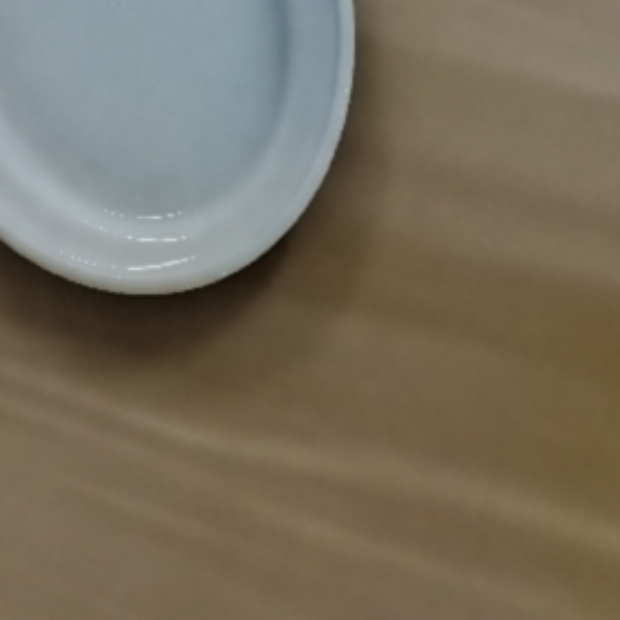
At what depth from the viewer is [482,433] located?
0.865 ft

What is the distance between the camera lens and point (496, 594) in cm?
25.8

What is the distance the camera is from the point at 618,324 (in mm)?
265

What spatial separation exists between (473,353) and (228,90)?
9.4 cm

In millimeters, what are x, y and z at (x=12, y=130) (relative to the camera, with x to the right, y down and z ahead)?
(-81, -49, 278)

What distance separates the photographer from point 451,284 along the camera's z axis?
0.885 ft

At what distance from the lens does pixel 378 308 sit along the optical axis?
270 millimetres

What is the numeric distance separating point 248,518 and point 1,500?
0.213 feet

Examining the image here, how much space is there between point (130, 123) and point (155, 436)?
83 mm

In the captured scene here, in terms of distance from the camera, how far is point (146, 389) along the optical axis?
0.272 m

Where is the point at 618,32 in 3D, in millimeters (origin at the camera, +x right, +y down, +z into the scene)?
(81, -73, 276)

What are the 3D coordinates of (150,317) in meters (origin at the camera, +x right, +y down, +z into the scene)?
(-0.042, 0.002, 0.275)

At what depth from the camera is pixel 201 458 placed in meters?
0.268

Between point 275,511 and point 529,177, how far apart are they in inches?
4.22

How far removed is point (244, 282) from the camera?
27.4 centimetres

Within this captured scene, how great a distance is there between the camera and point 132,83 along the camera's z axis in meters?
0.279

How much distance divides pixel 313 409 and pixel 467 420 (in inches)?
1.51
